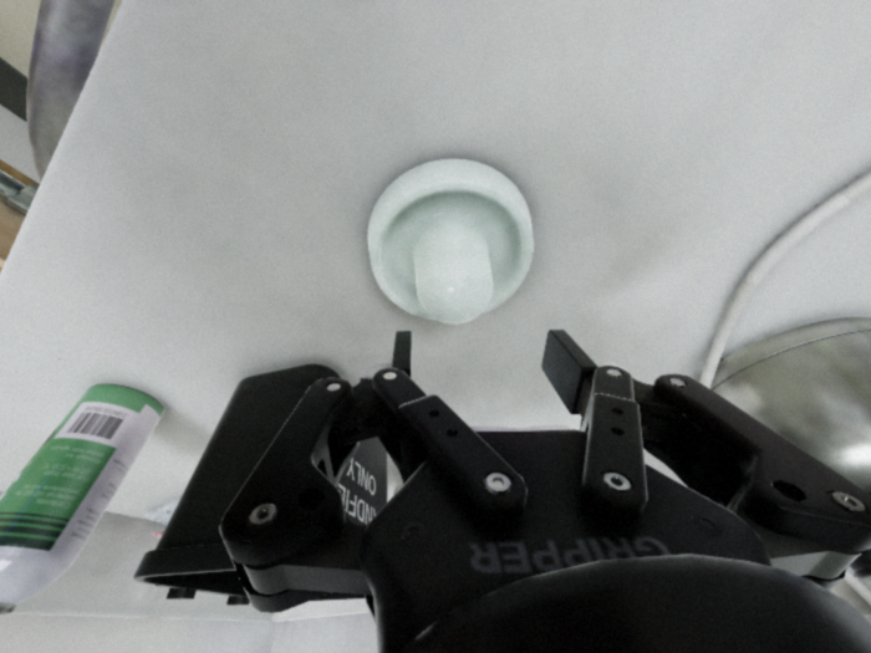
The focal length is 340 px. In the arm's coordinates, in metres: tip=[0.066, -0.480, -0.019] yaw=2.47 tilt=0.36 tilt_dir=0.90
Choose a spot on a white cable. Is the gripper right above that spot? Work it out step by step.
White cable: at (747, 287)
Spot straight below the gripper: (471, 311)
Gap right in the image ≈ 0.209 m
Gap up in the image ≈ -0.029 m, ignoring height (the point only appears above the landing spot because of the viewpoint)
Image right, in the arm's axes = (cos(yaw), sin(yaw)) = (cos(2.47), sin(2.47)) = (-0.783, 0.622)
Image up, in the arm's axes = (-sin(yaw), cos(yaw)) = (-0.622, -0.783)
Move = gap right · image right + gap up · image up = 0.209 · (-0.783, 0.622) + (-0.029) · (-0.622, -0.783) = (-0.146, 0.153) m
New position = tip + move = (0.066, -0.480) + (-0.146, 0.153) = (-0.080, -0.327) m
Distance to move = √((-0.146)² + 0.153²) = 0.211 m
Lined up (within 0.02 m)? 0.211 ≥ 0.02, so no
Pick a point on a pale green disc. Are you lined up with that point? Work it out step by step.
Pale green disc: at (419, 225)
Spot straight below the gripper: (471, 311)
Gap right in the image ≈ -0.027 m
Gap up in the image ≈ 0.018 m
Image right, in the arm's axes = (cos(yaw), sin(yaw)) = (cos(2.47), sin(2.47)) = (-0.783, 0.622)
Image up, in the arm's axes = (-sin(yaw), cos(yaw)) = (-0.622, -0.783)
Move = gap right · image right + gap up · image up = -0.027 · (-0.783, 0.622) + 0.018 · (-0.622, -0.783) = (0.010, -0.031) m
New position = tip + move = (0.066, -0.480) + (0.010, -0.031) = (0.076, -0.511) m
Distance to move = √(0.010² + (-0.031)²) = 0.033 m
Lined up (within 0.02 m)? 0.033 ≥ 0.02, so no
